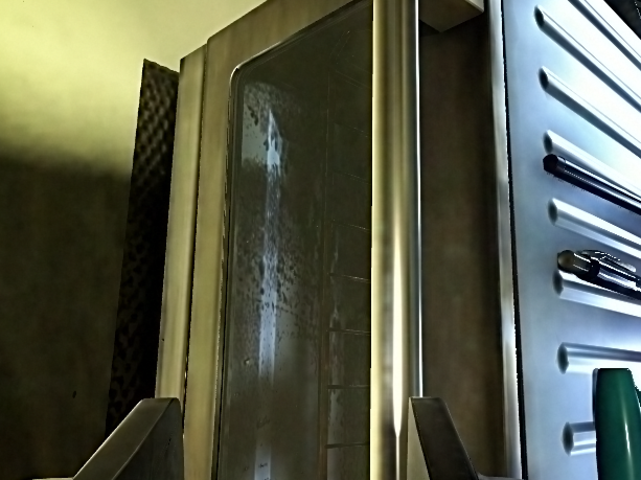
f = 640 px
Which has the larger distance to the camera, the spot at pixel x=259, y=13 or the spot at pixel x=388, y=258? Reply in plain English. the spot at pixel x=259, y=13
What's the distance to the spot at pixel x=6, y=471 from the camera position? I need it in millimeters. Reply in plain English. Looks like 331 mm.
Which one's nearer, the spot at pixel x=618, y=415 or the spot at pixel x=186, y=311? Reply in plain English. The spot at pixel x=618, y=415 is closer.
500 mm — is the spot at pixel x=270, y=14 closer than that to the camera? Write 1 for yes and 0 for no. 1
